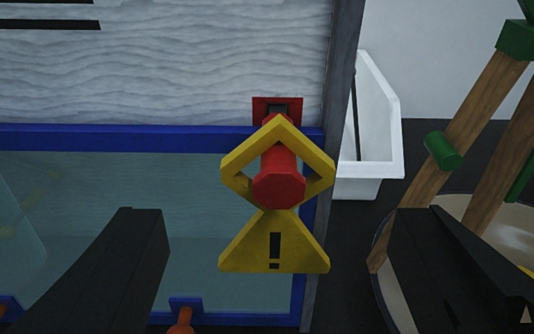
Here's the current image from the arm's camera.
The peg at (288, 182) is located 0.7 inches from the end effector's fingertips.
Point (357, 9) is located 3.4 inches from the end effector's fingertips.
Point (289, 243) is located 2.5 inches from the end effector's fingertips.
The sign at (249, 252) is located 2.8 inches from the end effector's fingertips.
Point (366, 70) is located 15.1 inches from the end effector's fingertips.
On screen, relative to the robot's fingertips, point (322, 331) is lower.
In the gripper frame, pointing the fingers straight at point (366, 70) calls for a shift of 5.0 inches to the right and 1.9 inches down.
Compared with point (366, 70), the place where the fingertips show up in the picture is lower.
